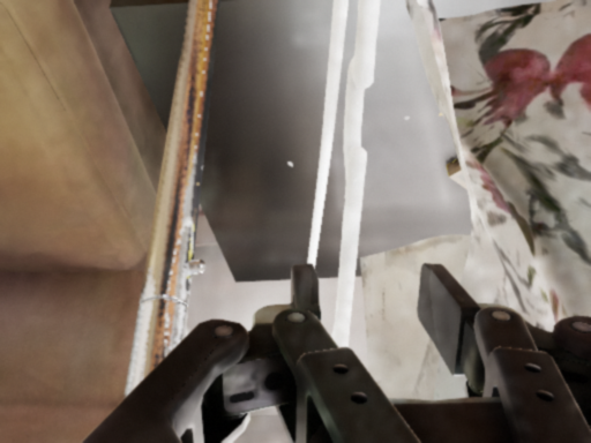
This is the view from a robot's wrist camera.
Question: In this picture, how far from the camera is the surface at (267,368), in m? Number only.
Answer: 0.119

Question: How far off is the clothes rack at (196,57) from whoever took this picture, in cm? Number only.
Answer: 33.7

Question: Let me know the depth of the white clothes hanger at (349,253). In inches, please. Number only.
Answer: 7.6

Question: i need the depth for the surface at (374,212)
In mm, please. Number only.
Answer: 707

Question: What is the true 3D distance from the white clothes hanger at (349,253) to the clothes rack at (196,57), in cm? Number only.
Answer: 21.3

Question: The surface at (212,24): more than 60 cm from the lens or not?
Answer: No

